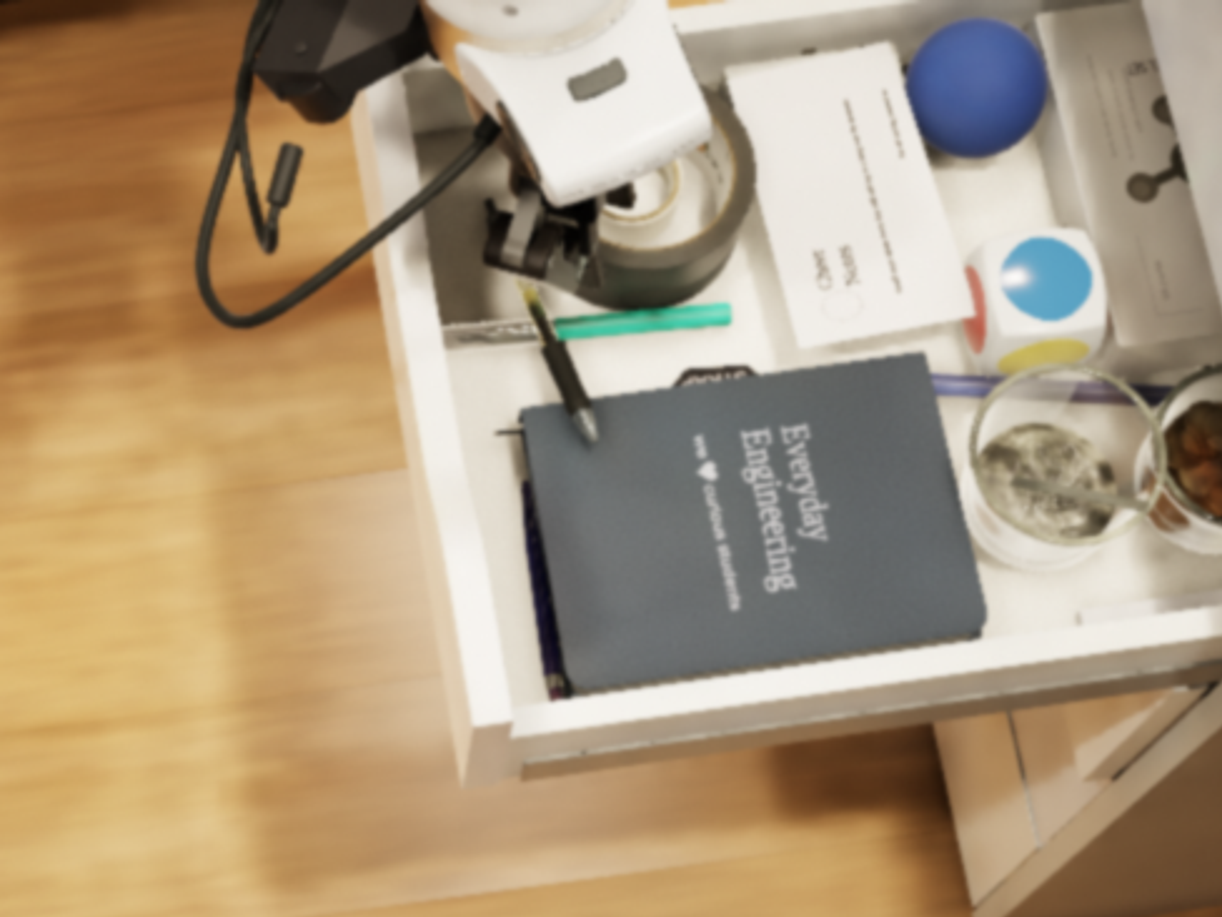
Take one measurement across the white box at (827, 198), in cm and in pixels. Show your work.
Real size ~ 7.8 cm
Edges: (763, 218), (928, 167)
Size in pixels = sqrt((928 - 763)**2 + (218 - 167)**2) = 173 px
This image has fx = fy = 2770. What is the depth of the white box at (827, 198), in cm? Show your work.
Depth = focal length * real size / size in pixels = 2770 * 7.8 / 173 = 124.9 cm
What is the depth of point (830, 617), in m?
1.172
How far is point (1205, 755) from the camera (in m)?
1.254
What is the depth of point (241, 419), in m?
1.774
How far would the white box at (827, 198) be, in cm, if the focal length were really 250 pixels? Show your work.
Depth = focal length * real size / size in pixels = 250 * 7.8 / 173 = 11.3 cm
